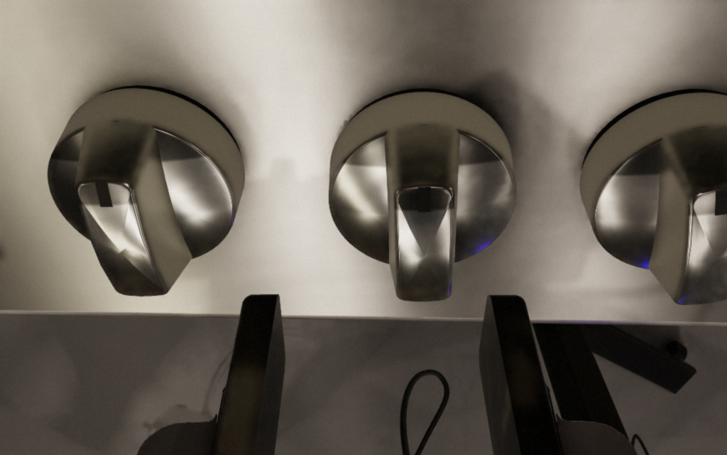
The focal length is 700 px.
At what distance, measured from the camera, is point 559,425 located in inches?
4.50

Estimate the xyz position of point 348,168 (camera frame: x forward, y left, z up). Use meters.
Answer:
(0.175, 0.004, 0.015)

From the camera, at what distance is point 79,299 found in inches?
9.43

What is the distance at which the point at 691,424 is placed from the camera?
1393 millimetres

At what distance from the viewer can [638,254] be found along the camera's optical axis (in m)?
0.191

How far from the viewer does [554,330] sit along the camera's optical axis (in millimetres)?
1137

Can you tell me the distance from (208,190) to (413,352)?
119.4 centimetres

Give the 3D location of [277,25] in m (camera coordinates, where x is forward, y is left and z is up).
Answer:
(0.168, 0.021, 0.049)

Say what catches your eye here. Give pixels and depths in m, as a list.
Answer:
- stove knob (106, 183): 0.159 m

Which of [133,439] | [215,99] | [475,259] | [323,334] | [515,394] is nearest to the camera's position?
[515,394]

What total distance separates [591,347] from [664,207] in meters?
1.154

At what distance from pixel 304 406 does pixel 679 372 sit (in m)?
0.714

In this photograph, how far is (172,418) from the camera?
1.436m

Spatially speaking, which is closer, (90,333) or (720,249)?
(720,249)

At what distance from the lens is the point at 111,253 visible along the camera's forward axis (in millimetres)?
170

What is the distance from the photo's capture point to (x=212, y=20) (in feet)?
0.551

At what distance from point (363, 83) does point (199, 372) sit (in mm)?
1286

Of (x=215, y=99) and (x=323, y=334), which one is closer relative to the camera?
(x=215, y=99)
